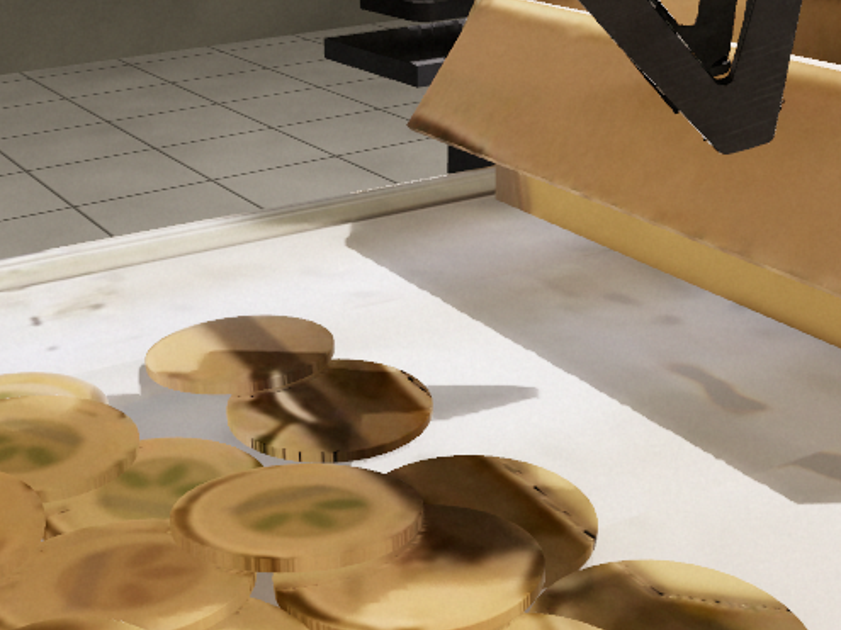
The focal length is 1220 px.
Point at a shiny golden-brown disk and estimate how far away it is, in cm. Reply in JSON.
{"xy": [279, 360], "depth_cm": 34.1}
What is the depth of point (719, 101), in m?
0.247
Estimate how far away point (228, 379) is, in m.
0.331
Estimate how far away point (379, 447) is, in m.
0.303
